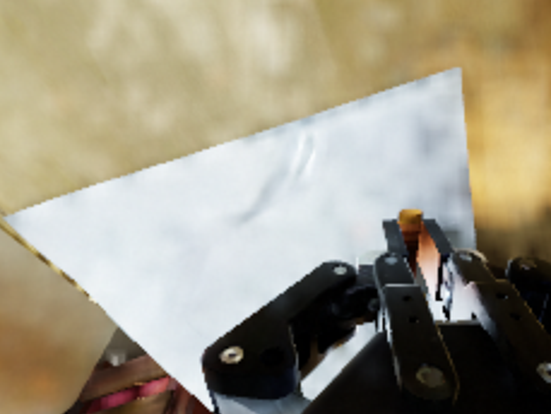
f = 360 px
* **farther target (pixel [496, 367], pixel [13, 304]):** pixel [13, 304]
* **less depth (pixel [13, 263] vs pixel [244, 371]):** pixel [244, 371]
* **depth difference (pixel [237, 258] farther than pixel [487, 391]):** 13.4cm
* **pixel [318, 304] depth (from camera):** 10.5cm
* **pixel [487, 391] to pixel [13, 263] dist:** 32.5cm
